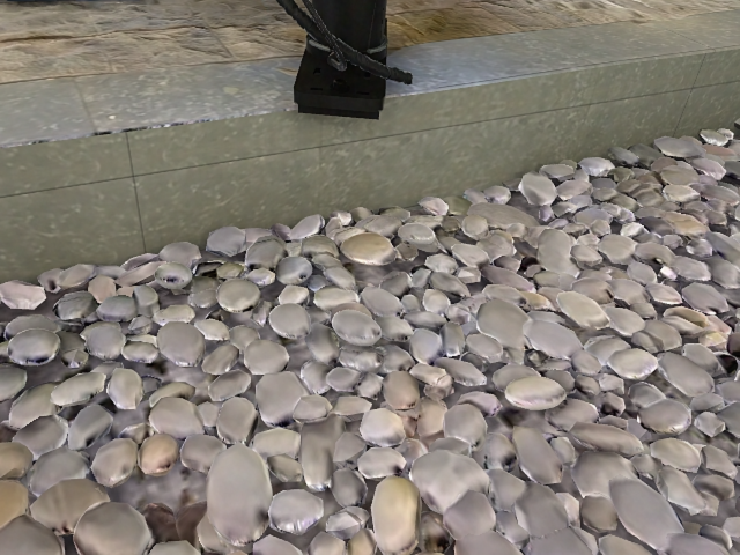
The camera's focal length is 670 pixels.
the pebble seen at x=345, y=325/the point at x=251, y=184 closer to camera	the pebble seen at x=345, y=325
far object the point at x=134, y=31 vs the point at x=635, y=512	the point at x=134, y=31
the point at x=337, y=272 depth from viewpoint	21 inches
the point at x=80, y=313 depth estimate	19 inches
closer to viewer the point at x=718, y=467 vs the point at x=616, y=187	the point at x=718, y=467
